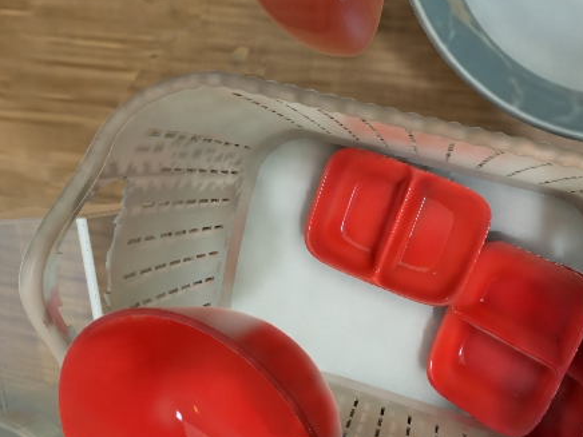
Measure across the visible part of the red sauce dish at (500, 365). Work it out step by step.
Actual span: about 8.6 cm
Edges: (469, 414), (546, 259)
Span in the image = sqrt((546 - 469)^2 + (414 - 259)^2) = 173 px
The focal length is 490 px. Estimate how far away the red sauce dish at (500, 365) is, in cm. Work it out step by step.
Depth = focal length * actual span / span in the image = 490 * 8.6 / 173 = 24.4 cm
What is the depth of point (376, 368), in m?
0.277
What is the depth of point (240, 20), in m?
0.260
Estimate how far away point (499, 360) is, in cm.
25.2
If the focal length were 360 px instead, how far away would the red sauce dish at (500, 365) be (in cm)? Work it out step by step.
Depth = focal length * actual span / span in the image = 360 * 8.6 / 173 = 17.9 cm
